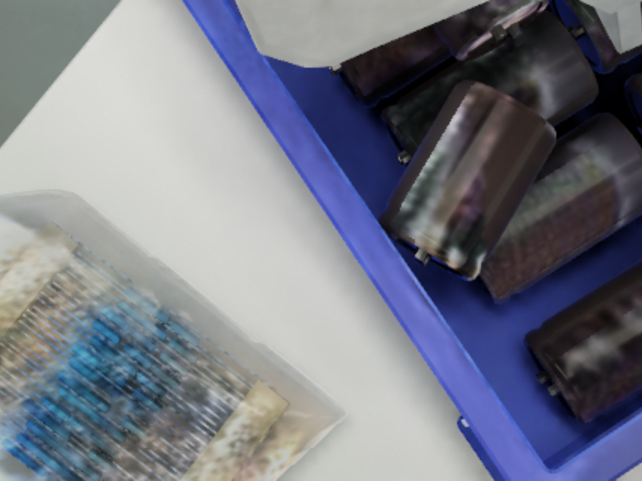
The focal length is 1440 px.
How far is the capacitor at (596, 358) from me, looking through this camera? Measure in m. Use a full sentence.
In camera coordinates, the capacitor at (596, 358) has a depth of 0.346 meters.
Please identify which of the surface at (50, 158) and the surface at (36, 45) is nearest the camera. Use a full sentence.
Comparing the surface at (50, 158) with the surface at (36, 45), the nearer to the camera is the surface at (50, 158).
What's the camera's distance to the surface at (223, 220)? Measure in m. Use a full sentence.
The camera is separated from the surface at (223, 220) by 0.390 meters.
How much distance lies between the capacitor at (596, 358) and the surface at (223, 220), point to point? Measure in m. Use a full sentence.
The distance separating the capacitor at (596, 358) and the surface at (223, 220) is roughly 0.108 meters.
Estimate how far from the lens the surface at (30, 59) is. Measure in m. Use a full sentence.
The surface at (30, 59) sits 1.197 meters from the camera.
